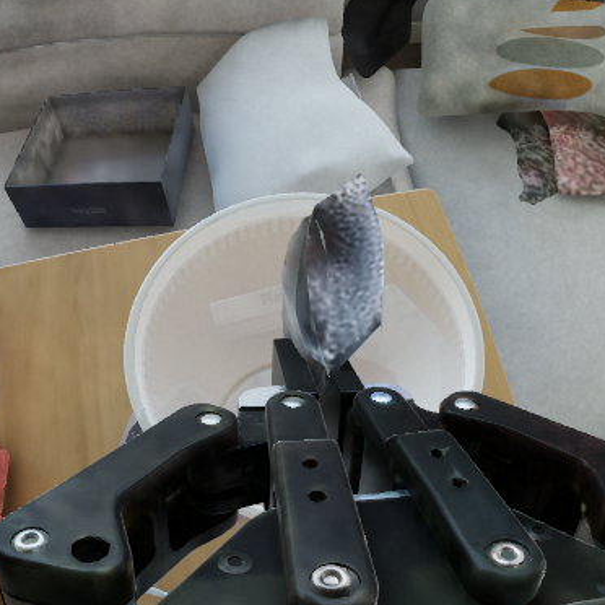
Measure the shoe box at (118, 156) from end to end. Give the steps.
Actual size ≈ 33.7 cm
Endpoints: (16, 159), (190, 155)
Apparent size = √((190 - 16)² + (159 - 155)²) = 174 px
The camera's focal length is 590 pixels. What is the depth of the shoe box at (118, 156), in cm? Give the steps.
Distance = focal length × actual size / apparent size = 590 × 33.7 / 174 = 114.3 cm
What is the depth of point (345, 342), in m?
0.150
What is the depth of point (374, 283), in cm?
15.8
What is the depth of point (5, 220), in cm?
113.3
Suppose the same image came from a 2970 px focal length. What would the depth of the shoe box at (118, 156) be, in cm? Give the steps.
Distance = focal length × actual size / apparent size = 2970 × 33.7 / 174 = 575.2 cm
